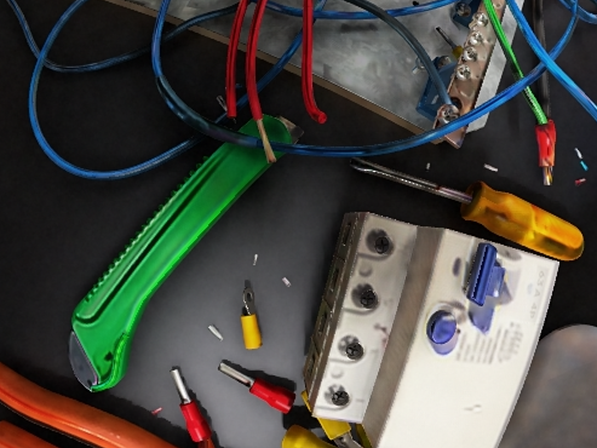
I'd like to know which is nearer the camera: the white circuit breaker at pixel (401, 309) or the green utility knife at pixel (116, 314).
The white circuit breaker.
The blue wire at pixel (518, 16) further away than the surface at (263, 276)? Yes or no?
No.
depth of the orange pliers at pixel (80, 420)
5.7in.
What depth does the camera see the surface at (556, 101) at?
7.1in.
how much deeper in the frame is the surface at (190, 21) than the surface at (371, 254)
1.2in.
